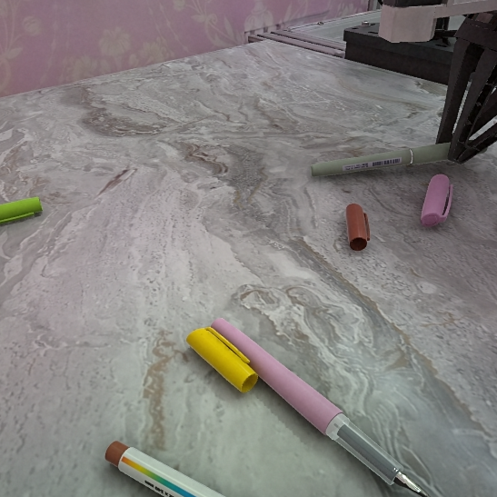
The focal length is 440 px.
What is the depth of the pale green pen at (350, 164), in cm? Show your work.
Physical span: about 8.1 cm
Endpoints: (310, 170), (412, 156)
Span in the image = sqrt((412 - 310)^2 + (170 - 156)^2) = 103 px
Depth = focal length * physical span / span in the image = 440 * 8.1 / 103 = 34.6 cm
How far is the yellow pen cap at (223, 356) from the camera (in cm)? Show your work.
Physical span: about 4.0 cm
Endpoints: (194, 330), (254, 385)
Span in the image = sqrt((254 - 194)^2 + (385 - 330)^2) = 81 px
Depth = focal length * physical span / span in the image = 440 * 4.0 / 81 = 21.7 cm
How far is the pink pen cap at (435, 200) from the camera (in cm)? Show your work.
Physical span: about 1.7 cm
Endpoints: (425, 198), (450, 204)
Span in the image = sqrt((450 - 425)^2 + (204 - 198)^2) = 26 px
Depth = focal length * physical span / span in the image = 440 * 1.7 / 26 = 28.8 cm
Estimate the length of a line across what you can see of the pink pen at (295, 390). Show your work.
Physical span: about 11.3 cm
Endpoints: (215, 320), (410, 490)
Span in the image = sqrt((410 - 215)^2 + (490 - 320)^2) = 259 px
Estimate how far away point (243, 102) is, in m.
0.515
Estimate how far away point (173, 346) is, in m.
0.232
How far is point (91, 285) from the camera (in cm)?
27.3
